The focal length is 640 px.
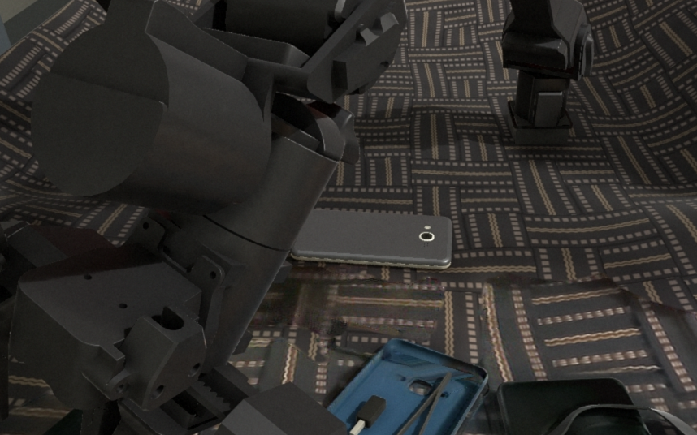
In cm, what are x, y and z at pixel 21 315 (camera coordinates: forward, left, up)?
(23.1, 11.7, -3.5)

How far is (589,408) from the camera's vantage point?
399mm

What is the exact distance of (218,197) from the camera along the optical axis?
23.3 centimetres

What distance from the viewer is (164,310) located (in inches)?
9.24

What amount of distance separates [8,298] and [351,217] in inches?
13.64

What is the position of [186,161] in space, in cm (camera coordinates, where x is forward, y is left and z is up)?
(20.5, 5.2, 1.8)

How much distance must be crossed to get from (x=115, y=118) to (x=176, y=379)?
9.6 centimetres

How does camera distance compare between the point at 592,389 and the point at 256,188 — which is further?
the point at 592,389

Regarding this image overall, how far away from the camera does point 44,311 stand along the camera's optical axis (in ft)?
0.73

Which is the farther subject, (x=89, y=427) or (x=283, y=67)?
(x=89, y=427)

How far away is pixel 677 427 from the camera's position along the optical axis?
382 mm

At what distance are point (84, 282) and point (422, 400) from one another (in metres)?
0.27

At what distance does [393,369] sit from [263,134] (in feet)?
0.91

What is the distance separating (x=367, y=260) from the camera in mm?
575

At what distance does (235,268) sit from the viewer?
10.52 inches

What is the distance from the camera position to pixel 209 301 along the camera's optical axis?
0.860ft

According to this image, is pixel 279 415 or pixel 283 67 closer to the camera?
pixel 283 67
